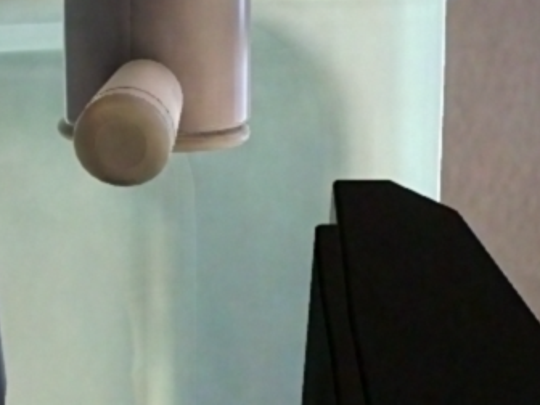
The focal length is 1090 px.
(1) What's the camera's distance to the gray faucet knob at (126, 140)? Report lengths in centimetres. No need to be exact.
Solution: Close to 9 centimetres.
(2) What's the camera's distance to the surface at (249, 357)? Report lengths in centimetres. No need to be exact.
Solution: Close to 24 centimetres.
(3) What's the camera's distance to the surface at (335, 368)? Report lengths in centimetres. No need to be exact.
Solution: Close to 7 centimetres.
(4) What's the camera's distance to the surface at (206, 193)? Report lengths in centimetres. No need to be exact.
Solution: Close to 25 centimetres.
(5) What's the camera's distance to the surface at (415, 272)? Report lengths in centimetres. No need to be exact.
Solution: Close to 8 centimetres.
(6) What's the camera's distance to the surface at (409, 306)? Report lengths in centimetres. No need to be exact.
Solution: Close to 8 centimetres.
